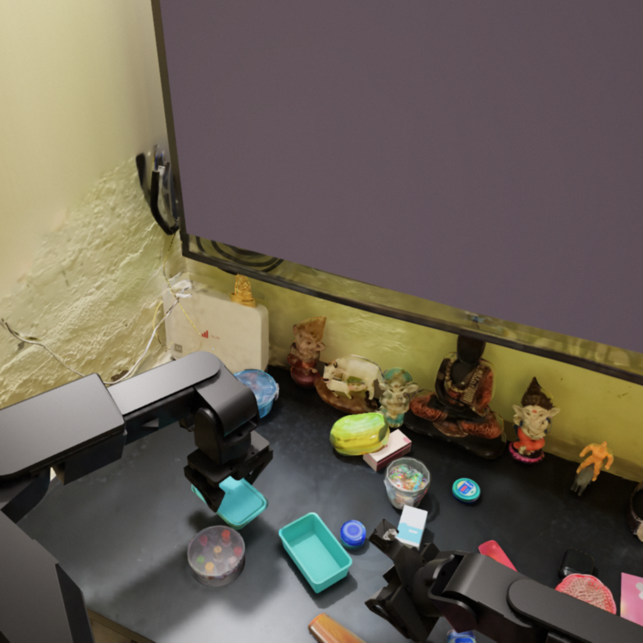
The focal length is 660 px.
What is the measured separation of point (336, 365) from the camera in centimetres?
122.5

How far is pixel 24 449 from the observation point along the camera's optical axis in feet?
2.357

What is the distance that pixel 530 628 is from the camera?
68.5 cm

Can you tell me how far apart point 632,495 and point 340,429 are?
491 millimetres

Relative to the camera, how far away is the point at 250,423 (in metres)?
0.912

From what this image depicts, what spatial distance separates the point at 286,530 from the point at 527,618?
0.416 meters

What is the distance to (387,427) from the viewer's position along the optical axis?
44.96 inches

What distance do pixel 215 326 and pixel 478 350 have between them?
0.492 meters

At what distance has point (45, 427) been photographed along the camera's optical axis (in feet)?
2.427

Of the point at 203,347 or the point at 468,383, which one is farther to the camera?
the point at 203,347

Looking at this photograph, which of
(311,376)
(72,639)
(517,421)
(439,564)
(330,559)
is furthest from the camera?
(311,376)

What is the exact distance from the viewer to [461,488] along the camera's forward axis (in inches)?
43.21

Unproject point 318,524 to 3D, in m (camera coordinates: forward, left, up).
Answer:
(1.020, 0.005, -0.311)

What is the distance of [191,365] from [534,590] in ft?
1.600

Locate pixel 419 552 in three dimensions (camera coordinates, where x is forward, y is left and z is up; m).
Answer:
(0.862, -0.127, -0.300)

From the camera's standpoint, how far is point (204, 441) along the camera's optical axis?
890 mm

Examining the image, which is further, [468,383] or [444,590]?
[468,383]
